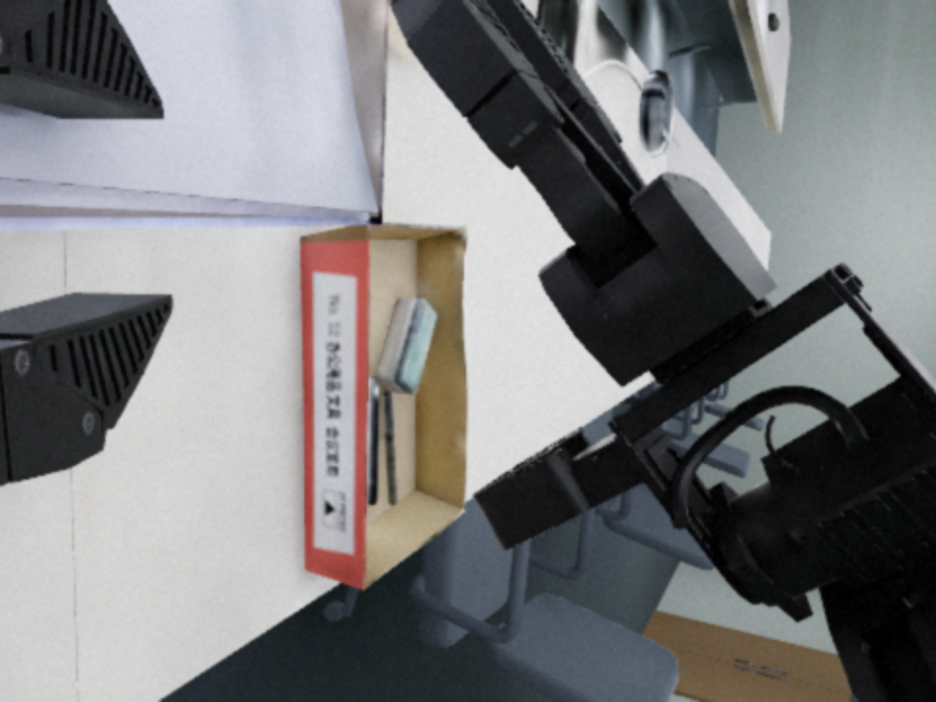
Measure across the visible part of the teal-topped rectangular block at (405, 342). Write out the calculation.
True size ≈ 10.4 cm
Opposite edges: (394, 391), (417, 298)
Size in pixels = √((417 − 394)² + (391 − 298)²) = 96 px
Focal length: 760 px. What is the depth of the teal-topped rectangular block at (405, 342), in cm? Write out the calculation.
Depth = focal length × true size ÷ size in pixels = 760 × 10.4 ÷ 96 = 82.3 cm
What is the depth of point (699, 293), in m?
0.247
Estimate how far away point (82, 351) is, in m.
0.157
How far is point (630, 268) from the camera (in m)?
0.256
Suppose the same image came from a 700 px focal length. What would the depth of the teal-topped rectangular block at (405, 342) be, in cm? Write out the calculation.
Depth = focal length × true size ÷ size in pixels = 700 × 10.4 ÷ 96 = 75.8 cm
